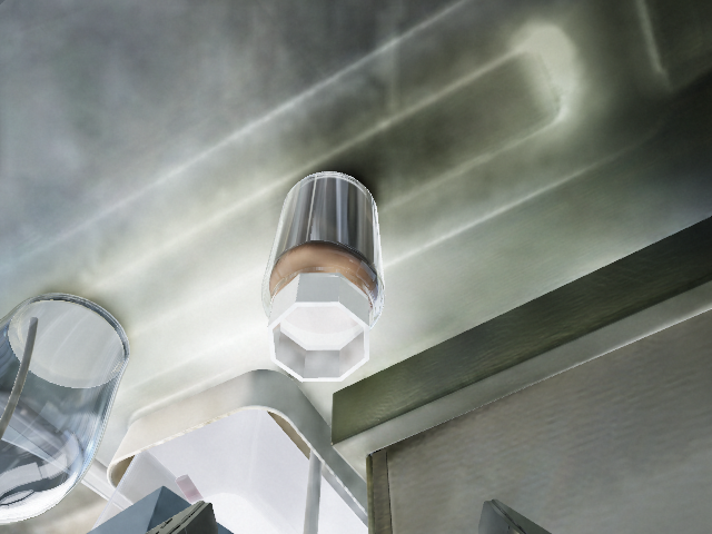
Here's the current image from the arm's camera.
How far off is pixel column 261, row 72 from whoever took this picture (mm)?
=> 202
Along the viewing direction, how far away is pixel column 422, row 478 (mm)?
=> 233
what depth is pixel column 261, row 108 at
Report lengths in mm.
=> 209
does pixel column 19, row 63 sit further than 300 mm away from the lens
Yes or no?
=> no
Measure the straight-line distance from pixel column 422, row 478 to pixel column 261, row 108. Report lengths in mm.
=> 170
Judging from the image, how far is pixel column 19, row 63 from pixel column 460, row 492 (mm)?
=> 239
